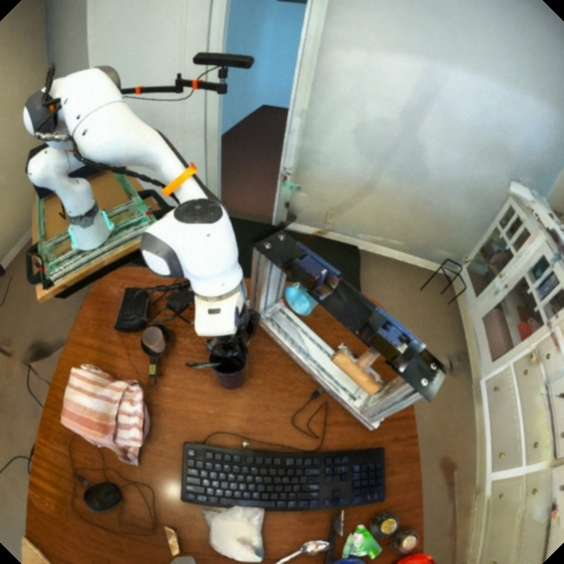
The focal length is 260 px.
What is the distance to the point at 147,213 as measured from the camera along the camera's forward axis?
896 mm

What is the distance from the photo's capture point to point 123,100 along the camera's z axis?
30.7 cm

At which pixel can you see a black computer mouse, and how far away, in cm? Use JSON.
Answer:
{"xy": [109, 498], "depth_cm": 34.3}

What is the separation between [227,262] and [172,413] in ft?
1.335

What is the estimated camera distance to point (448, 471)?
1095 millimetres

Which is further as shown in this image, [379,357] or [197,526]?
[379,357]

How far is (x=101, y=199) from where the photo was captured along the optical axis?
40.33 inches

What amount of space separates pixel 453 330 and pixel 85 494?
7.590 ft

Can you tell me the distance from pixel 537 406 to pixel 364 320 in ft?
4.690

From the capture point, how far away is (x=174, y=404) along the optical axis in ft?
1.772

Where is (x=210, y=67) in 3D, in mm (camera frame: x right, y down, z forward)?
(-467, -1396, 1279)

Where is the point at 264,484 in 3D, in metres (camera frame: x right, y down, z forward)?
(-0.036, 0.423, 0.440)

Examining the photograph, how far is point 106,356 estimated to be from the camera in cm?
57.8

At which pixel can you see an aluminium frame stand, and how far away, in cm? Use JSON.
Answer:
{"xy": [343, 296], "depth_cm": 46.8}

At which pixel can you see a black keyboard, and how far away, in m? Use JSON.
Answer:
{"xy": [286, 475], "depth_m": 0.455}

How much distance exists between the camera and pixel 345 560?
0.320m

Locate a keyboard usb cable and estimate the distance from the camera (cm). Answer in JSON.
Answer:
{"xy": [314, 394], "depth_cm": 59.4}

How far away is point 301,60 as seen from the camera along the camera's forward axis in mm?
1203

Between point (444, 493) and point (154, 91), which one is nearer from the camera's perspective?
point (154, 91)

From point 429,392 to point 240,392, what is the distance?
0.415 meters
